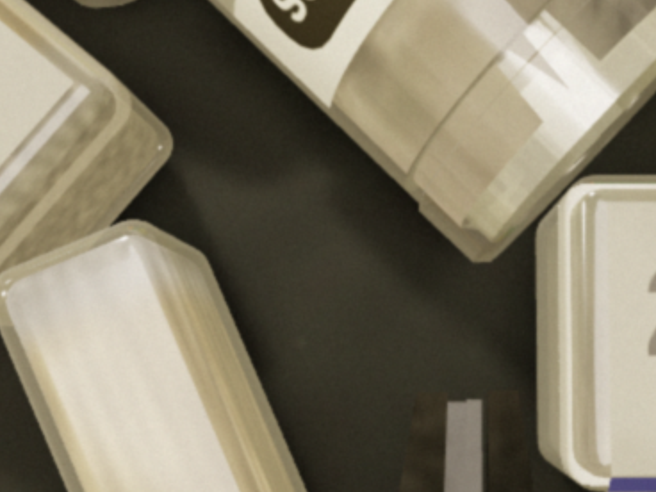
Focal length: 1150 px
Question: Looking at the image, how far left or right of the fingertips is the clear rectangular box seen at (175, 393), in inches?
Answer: Left 2 inches.

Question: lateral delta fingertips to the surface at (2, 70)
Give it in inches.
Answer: Left 3 inches.

